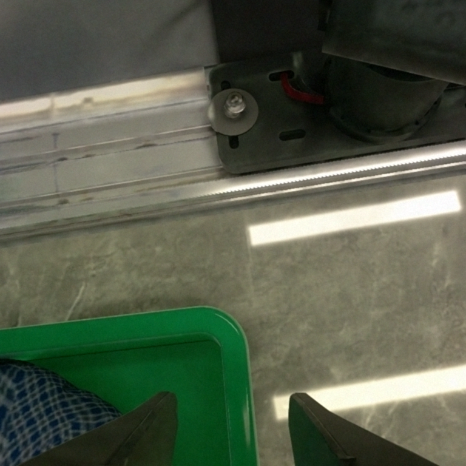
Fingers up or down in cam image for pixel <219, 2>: up
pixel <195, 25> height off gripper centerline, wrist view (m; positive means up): 0.23
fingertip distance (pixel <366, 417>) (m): 0.12
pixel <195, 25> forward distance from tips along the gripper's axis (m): 0.11
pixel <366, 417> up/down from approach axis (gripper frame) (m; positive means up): -0.02
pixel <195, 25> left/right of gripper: left
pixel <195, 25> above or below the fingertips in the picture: above
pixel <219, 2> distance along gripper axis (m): 0.10
